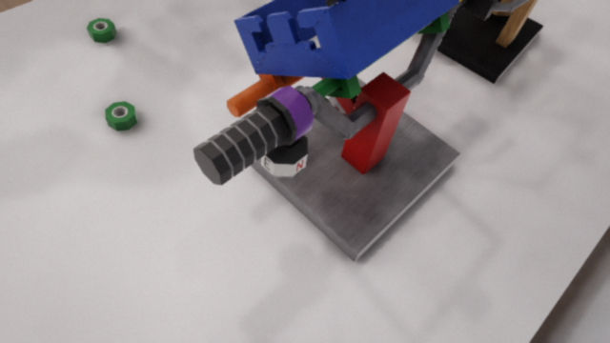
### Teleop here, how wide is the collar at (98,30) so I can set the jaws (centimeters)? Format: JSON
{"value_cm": 3.0}

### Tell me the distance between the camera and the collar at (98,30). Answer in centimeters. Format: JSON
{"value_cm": 47.0}

